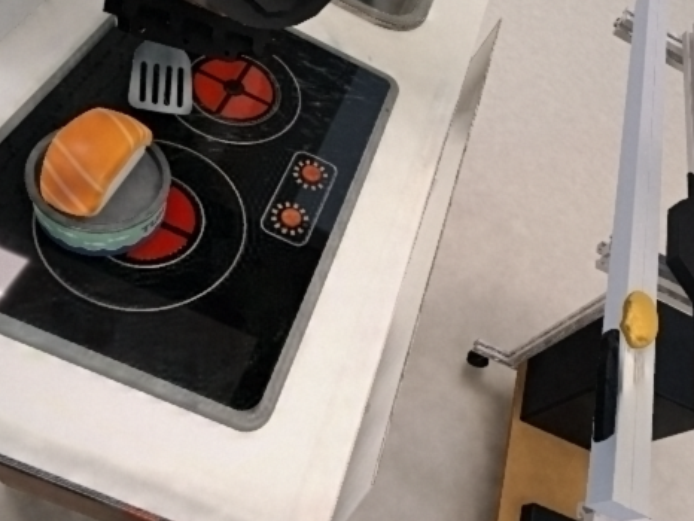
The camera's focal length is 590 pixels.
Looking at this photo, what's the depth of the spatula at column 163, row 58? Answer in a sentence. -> Looking through the camera, the spatula at column 163, row 58 is about 34.9 centimeters away.
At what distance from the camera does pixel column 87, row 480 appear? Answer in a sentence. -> In camera coordinates, pixel column 87, row 480 has a depth of 26.9 centimeters.
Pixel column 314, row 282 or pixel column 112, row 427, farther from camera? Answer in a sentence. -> Out of pixel column 314, row 282 and pixel column 112, row 427, the one further from the camera is pixel column 314, row 282.
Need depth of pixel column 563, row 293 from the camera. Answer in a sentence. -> Pixel column 563, row 293 appears at a camera distance of 130.1 centimeters.
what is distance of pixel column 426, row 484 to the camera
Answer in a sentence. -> Along the camera's viewing axis, pixel column 426, row 484 is 101.5 centimeters out.
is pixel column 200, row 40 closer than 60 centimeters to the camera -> Yes.
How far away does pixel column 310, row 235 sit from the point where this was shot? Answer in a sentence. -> The range from the camera to pixel column 310, row 235 is 35.5 centimeters.
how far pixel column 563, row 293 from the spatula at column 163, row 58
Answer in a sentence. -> The straight-line distance between pixel column 563, row 293 and the spatula at column 163, row 58 is 113.7 centimeters.
